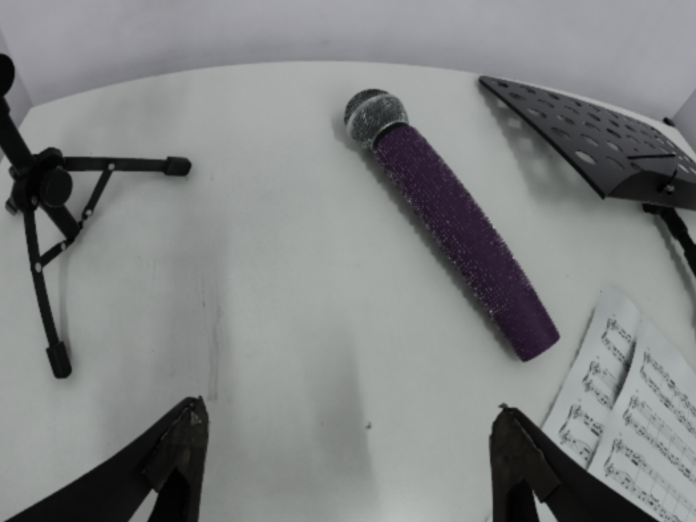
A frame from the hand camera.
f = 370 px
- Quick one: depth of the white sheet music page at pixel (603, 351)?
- Roughly 8.9 in.
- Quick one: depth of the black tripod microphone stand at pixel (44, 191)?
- Roughly 6.0 in.
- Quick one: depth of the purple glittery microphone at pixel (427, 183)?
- Roughly 9.3 in.
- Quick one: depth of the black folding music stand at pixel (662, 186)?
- Roughly 8.1 in.
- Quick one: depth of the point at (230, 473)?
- Roughly 6.5 in.
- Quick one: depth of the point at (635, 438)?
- Roughly 7.6 in.
